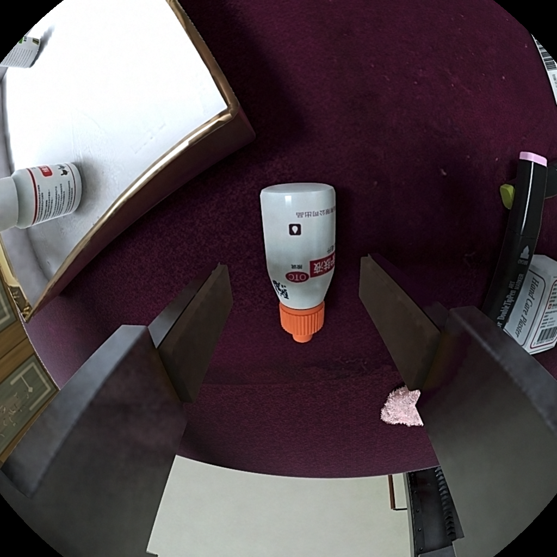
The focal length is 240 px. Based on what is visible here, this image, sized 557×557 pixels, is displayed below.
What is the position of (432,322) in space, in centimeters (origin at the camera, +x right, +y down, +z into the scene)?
(2.9, 0.9, 4.0)

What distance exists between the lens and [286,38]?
0.073m

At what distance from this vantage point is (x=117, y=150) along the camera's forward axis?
10.2 cm

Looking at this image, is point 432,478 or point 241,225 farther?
point 432,478

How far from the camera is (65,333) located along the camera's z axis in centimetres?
18.6

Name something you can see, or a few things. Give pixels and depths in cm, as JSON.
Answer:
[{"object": "white pill bottle", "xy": [36, 202], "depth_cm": 8.1}]

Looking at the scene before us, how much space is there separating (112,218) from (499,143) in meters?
0.185

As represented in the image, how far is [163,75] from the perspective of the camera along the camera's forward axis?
8.3 cm

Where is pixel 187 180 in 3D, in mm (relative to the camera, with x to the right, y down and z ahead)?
(-44, -47, 105)

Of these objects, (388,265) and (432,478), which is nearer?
(388,265)

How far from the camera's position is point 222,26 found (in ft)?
0.235

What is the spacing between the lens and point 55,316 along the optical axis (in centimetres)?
17.8

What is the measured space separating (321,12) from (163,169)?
0.107 meters

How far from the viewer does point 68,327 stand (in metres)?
0.179

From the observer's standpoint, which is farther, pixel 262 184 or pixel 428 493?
pixel 428 493

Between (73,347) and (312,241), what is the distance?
275 mm

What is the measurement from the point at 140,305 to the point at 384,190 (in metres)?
0.159

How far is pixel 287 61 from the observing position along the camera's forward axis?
7.8 centimetres
